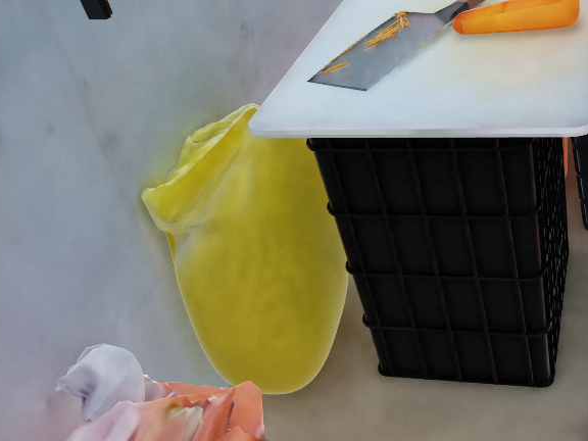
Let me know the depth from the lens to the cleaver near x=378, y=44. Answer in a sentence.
The depth is 96.5 cm.
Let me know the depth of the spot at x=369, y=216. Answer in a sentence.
The depth is 97.2 cm.
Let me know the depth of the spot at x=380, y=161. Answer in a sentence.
The depth is 92.3 cm.
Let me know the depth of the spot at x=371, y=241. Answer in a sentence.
The depth is 100.3 cm.
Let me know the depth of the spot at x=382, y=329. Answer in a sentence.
The depth is 108.9 cm.
